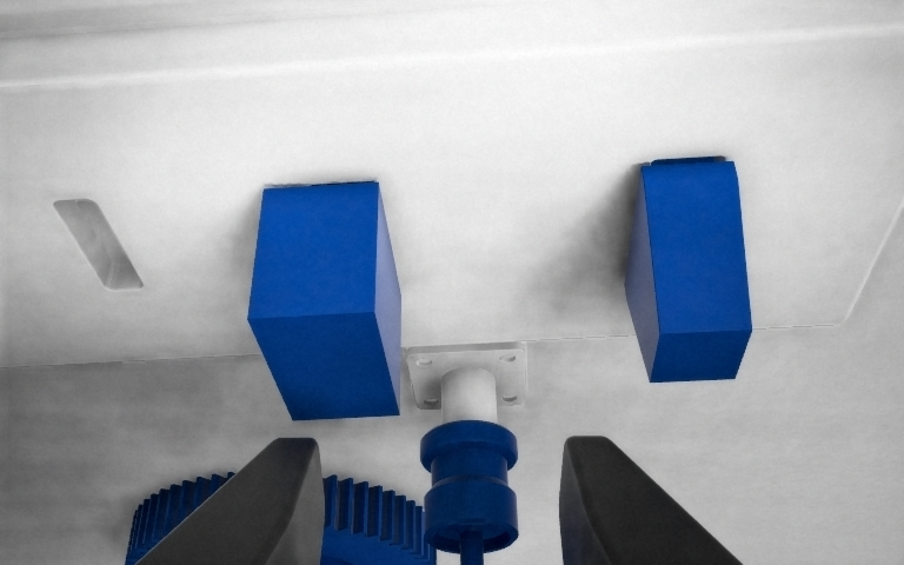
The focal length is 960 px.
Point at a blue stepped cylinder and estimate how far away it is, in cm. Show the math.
Pixel: (483, 510)
Edge pixels: (426, 493), (514, 492)
Size in pixels = √((514 − 426)² + (493 − 492)²) = 88 px
Real size ≈ 1.2 cm
Distance = focal length × real size ÷ size in pixels = 960 × 1.2 ÷ 88 = 13.1 cm
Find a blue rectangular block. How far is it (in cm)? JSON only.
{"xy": [678, 239], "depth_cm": 9.4}
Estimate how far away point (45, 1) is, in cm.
9.0
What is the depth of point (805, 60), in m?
0.09
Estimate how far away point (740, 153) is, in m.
0.10
